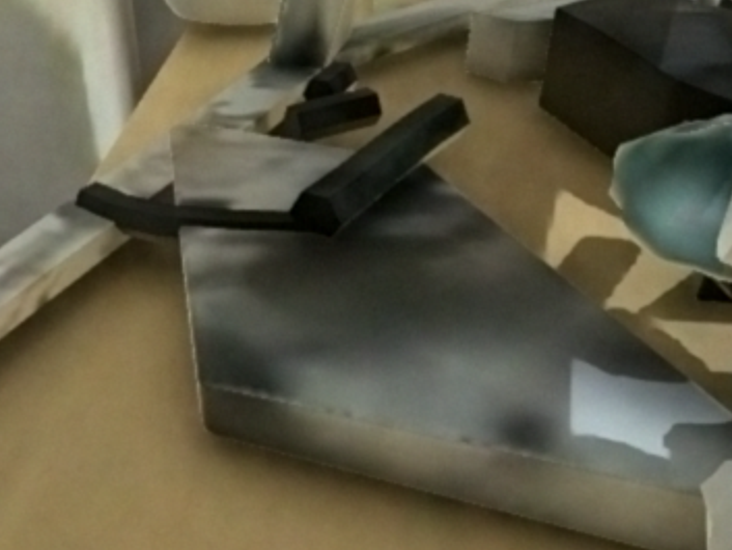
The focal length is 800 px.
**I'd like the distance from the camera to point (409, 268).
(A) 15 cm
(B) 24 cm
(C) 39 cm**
(A)

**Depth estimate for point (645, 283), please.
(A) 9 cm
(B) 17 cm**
(B)

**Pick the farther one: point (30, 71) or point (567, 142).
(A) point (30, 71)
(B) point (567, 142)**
(A)

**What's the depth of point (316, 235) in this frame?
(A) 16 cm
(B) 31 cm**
(A)

